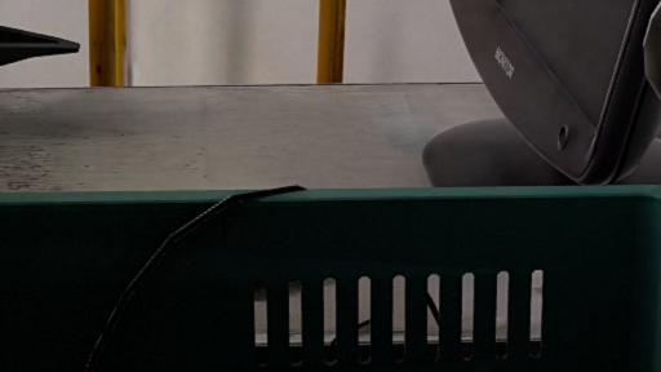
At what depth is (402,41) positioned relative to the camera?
2.781m

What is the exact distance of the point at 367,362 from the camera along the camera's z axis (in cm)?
95.6

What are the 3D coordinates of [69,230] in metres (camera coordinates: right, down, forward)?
(-0.129, 0.022, 0.927)

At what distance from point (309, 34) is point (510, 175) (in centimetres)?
158.3

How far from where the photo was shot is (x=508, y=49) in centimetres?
121.9

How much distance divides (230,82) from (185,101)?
4.443 feet

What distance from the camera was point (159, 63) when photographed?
2758mm

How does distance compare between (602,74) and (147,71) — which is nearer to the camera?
(602,74)

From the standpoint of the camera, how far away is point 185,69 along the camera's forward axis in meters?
2.764

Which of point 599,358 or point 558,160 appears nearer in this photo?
point 599,358

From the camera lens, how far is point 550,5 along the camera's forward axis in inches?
45.62

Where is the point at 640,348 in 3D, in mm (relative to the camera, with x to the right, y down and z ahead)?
(158, 82, 959)

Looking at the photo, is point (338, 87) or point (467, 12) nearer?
point (467, 12)

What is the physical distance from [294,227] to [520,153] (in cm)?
34.0

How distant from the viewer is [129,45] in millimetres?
2745

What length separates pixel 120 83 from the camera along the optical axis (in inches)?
86.83

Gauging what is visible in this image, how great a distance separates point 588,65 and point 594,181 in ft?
0.268
